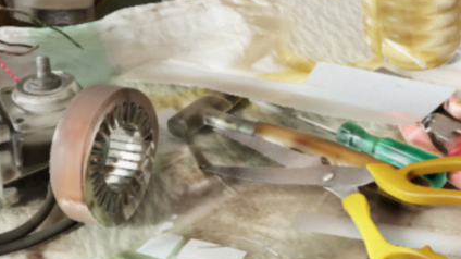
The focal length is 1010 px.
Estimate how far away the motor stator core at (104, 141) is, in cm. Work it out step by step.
Physical size ≈ 8.9 cm
Opposite edges: (89, 222), (116, 86)
Apparent size = sqrt((116 - 89)^2 + (222 - 86)^2) = 139 px
Depth = focal length * physical size / apparent size = 1010 * 8.9 / 139 = 64.7 cm
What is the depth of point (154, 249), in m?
0.652
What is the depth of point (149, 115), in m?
0.681
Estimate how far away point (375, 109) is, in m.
0.770
